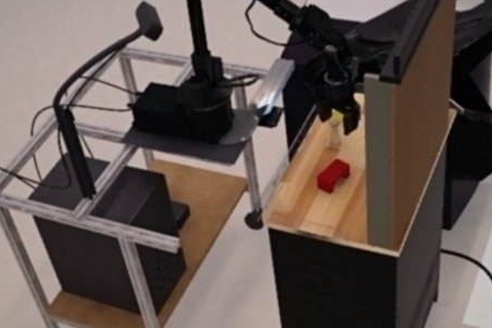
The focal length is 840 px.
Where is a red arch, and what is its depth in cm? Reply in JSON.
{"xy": [343, 169], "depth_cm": 153.6}
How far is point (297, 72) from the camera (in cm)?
194.7
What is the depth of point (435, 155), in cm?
156.0
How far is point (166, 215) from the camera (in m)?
1.790
